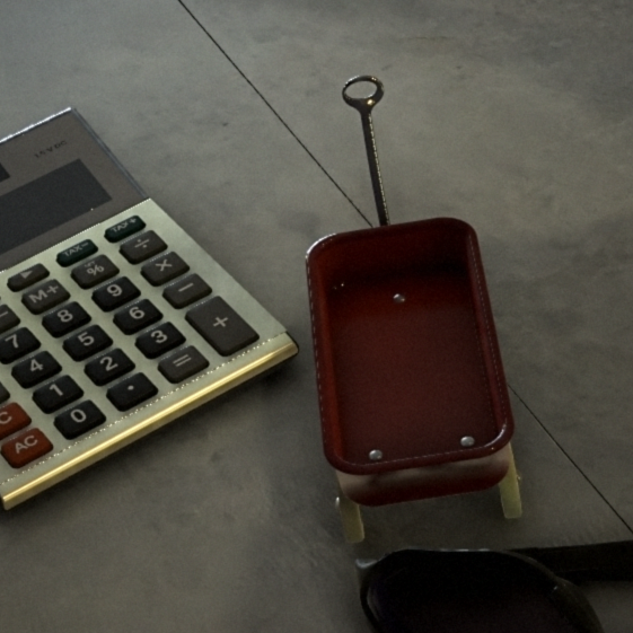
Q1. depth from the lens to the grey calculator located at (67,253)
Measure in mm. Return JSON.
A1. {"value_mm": 680}

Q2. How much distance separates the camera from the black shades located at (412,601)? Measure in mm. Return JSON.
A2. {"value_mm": 538}

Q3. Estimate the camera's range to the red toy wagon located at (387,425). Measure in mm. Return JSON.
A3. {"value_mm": 582}

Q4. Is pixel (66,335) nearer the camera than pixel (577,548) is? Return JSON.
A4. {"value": false}

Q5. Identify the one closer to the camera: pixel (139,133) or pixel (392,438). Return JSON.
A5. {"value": "pixel (392,438)"}

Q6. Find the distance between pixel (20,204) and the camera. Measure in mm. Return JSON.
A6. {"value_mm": 698}

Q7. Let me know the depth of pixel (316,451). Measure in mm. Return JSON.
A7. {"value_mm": 617}

